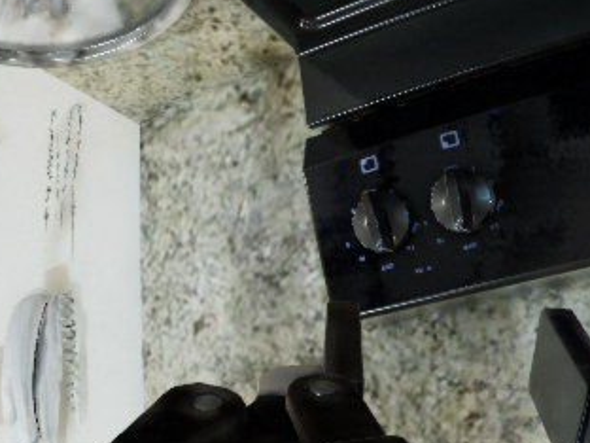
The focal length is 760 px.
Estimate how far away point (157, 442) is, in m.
0.11
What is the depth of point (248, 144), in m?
0.83
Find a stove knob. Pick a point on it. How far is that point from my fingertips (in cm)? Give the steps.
Where the fingertips would meet: at (445, 343), depth ≈ 16.9 cm
Stove knob: at (451, 205), depth ≈ 56.7 cm
Forward = object depth - fingertip depth = 56.7 - 16.9 = 39.8 cm
Right of the fingertips ≈ 8.1 cm
Down from the fingertips ≈ -10.0 cm
Straight-line distance = sqrt(forward^2 + right^2 + down^2) = sqrt(39.8^2 + 8.1^2 + (-10.0)^2) = 41.8 cm
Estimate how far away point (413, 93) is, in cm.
65.3
